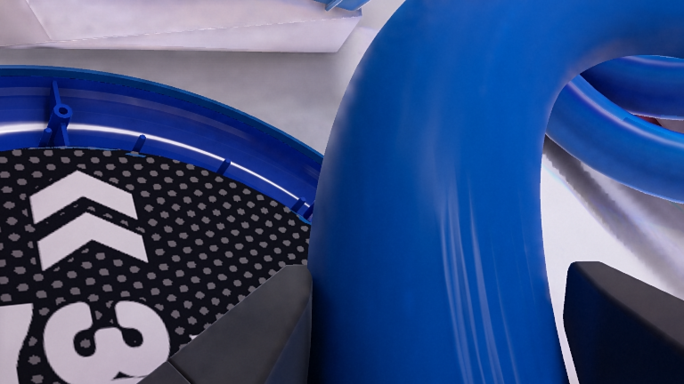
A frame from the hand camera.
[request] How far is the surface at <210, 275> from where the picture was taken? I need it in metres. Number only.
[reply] 0.254
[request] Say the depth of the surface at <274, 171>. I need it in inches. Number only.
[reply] 12.3
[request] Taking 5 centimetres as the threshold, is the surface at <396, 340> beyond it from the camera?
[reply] Yes
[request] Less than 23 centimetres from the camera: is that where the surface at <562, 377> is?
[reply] Yes
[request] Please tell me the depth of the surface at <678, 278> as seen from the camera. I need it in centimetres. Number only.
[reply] 42.4
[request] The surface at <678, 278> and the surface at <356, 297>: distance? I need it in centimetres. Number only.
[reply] 38.1
